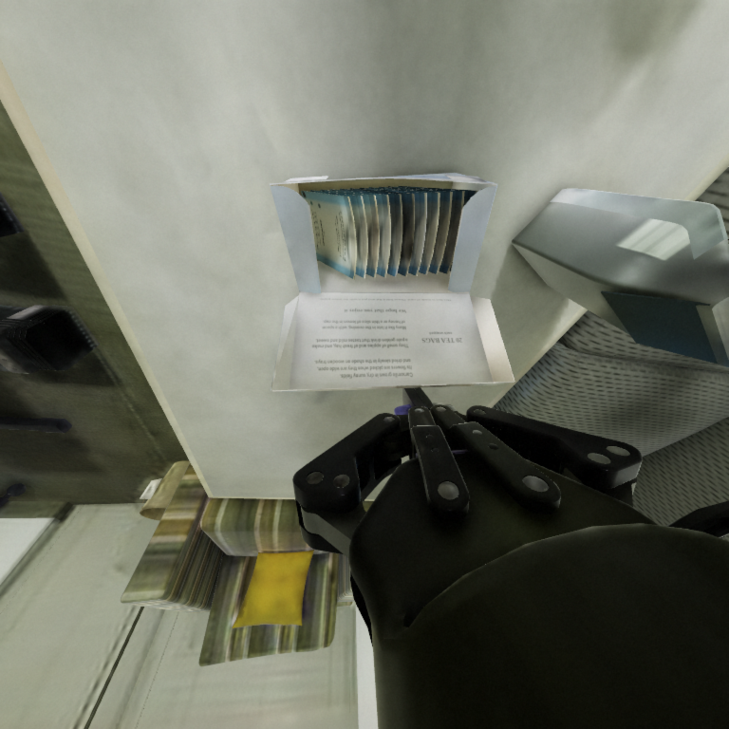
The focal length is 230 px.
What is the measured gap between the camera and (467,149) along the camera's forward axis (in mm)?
182

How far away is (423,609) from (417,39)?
0.894ft

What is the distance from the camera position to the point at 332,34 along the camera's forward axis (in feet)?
0.47

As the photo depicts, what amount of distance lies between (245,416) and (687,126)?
22.76 inches

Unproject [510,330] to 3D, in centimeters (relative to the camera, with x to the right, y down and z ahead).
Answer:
(19.5, -4.5, 30.4)

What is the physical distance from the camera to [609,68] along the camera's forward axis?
0.16 m

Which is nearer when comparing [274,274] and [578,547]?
[578,547]

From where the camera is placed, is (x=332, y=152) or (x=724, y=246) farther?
(x=332, y=152)

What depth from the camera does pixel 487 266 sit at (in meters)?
0.24

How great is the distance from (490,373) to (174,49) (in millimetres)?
285

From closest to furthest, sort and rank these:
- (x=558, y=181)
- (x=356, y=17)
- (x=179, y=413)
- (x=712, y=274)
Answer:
(x=712, y=274)
(x=356, y=17)
(x=558, y=181)
(x=179, y=413)

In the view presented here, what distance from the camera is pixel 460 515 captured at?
0.199 ft

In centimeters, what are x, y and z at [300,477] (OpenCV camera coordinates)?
(-2.3, 4.0, 8.1)

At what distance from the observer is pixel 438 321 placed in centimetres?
16.0

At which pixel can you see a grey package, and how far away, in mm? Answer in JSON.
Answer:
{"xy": [644, 246], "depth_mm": 133}

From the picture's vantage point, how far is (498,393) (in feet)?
1.28

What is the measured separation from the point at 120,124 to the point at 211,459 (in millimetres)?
512

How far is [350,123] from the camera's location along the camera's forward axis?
0.553 ft
